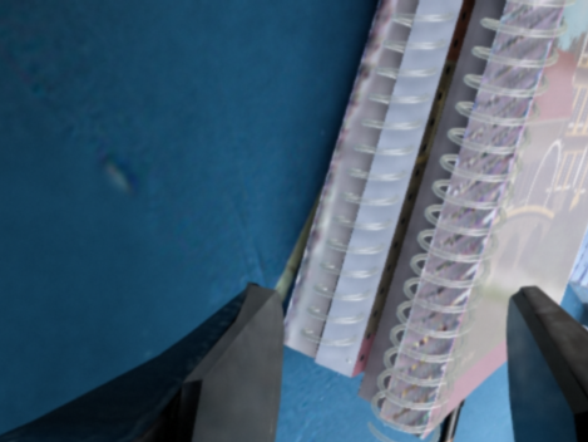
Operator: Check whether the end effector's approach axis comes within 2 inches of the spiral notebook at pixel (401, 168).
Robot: No.
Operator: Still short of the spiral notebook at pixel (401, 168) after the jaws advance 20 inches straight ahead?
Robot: No.
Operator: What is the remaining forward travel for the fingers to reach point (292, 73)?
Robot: To be level with point (292, 73), the gripper must still advance 6.6 inches.
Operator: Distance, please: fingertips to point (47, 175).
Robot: Right now, point (47, 175) is 5.4 inches from the gripper tips.
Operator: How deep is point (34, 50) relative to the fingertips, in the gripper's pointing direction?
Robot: Moving straight along its axis, the tool tip reaches the level of point (34, 50) after 3.6 inches.
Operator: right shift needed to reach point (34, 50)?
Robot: No.
